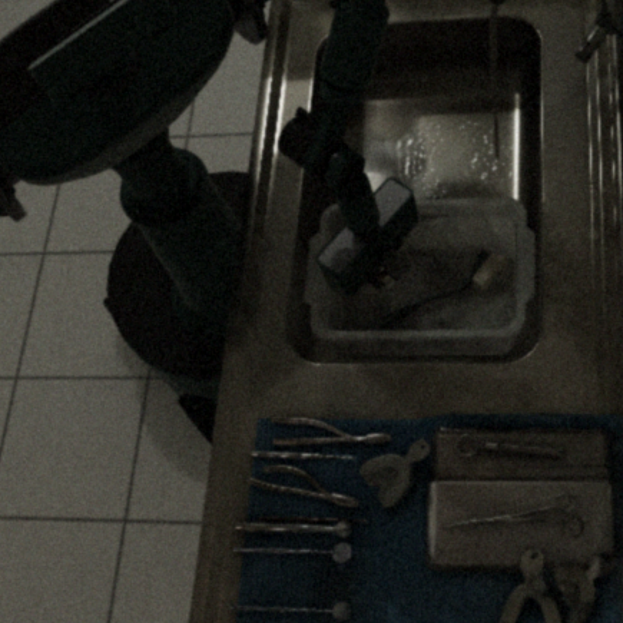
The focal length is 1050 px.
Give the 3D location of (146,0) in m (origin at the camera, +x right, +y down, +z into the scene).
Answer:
(-0.165, -0.311, 1.048)

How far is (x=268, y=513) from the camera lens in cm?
131.0

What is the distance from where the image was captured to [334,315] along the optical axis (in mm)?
1488

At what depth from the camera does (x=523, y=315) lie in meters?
1.354

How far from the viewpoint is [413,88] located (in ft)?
5.498

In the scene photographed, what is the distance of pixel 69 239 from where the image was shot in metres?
2.651

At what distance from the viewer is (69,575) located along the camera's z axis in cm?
229.0

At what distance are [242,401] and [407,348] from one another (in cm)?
24.6

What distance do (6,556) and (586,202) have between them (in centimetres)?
156.3

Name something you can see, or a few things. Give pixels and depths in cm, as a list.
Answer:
- steel hemostat scissors (490, 520): 122.5 cm
- flat tray (582, 444): 123.7 cm
- impression tray (533, 564): 118.9 cm
- forceps (373, 438): 130.9 cm
- chrome faucet (622, 26): 136.3 cm
- blue cloth (421, 610): 122.1 cm

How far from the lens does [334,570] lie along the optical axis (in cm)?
126.3

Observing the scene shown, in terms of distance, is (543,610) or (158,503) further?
(158,503)

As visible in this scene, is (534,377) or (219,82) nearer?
(534,377)

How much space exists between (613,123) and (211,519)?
0.754 meters

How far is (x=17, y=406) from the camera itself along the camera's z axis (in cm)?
248.8

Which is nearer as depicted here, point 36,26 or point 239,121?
point 36,26

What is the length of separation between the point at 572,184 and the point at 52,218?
164.1 cm

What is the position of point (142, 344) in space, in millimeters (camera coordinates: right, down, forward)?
(-345, 67, 2166)
